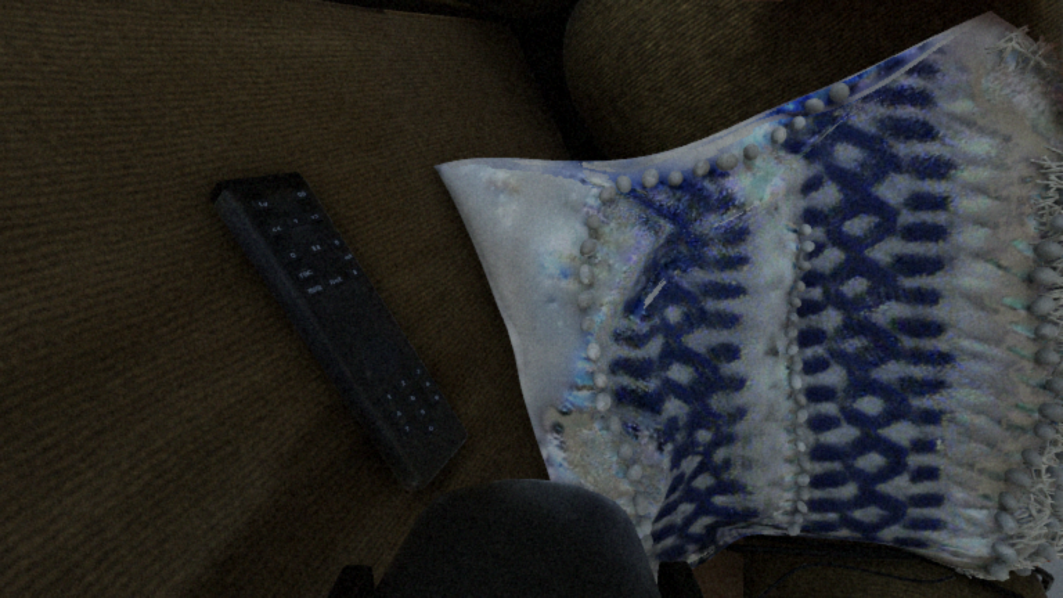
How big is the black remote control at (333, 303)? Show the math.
True size ~ 17.7 cm
Opposite edges: (249, 177), (442, 467)
Apparent size = sqrt((442 - 249)**2 + (467 - 177)**2) = 348 px
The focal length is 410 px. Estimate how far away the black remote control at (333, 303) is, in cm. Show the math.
Distance from the camera = focal length * true size / apparent size = 410 * 17.7 / 348 = 20.9 cm
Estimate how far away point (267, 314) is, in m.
0.203
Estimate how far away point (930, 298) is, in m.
0.279
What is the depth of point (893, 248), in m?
0.279
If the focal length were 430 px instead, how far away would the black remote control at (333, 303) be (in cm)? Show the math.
Distance from the camera = focal length * true size / apparent size = 430 * 17.7 / 348 = 21.9 cm
